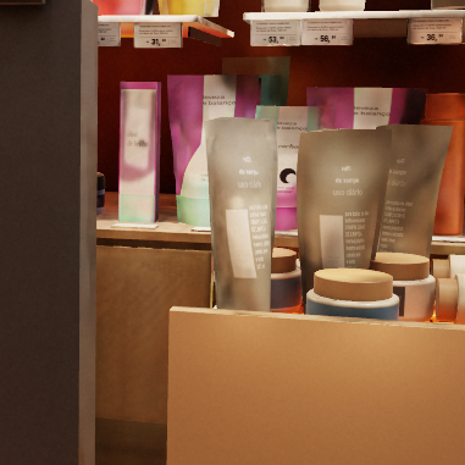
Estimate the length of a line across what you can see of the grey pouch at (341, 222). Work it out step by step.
Physical size ≈ 9.7 cm
Edge pixels: (296, 222), (382, 222)
Size in pixels = 382 - 296 = 86 px
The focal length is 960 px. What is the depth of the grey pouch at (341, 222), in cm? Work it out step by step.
Distance from the camera = focal length * physical size / size in pixels = 960 * 9.7 / 86 = 108.3 cm
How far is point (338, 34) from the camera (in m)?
1.221
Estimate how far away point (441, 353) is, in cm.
88.2
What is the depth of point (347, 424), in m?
0.911
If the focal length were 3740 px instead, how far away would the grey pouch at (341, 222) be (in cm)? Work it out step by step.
Distance from the camera = focal length * physical size / size in pixels = 3740 * 9.7 / 86 = 421.8 cm
